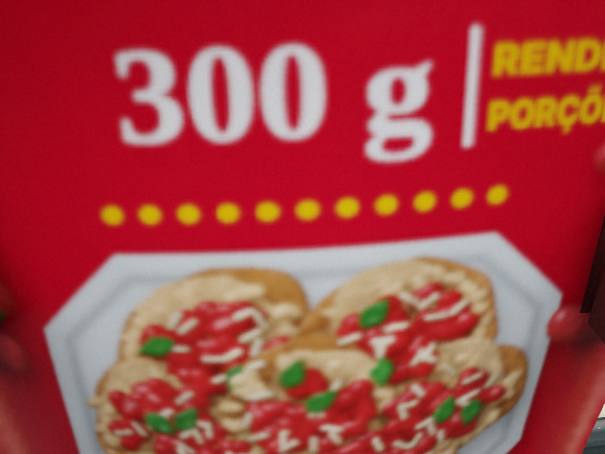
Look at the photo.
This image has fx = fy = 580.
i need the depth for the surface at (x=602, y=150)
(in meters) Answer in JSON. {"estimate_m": 0.062}
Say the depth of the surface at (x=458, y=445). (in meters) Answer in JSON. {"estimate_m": 0.077}
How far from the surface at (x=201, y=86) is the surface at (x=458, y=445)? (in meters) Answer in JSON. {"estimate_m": 0.057}
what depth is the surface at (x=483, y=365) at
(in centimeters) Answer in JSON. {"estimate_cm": 7.2}
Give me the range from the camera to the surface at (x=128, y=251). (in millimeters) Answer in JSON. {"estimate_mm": 63}
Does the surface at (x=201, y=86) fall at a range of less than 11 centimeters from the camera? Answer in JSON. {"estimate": true}
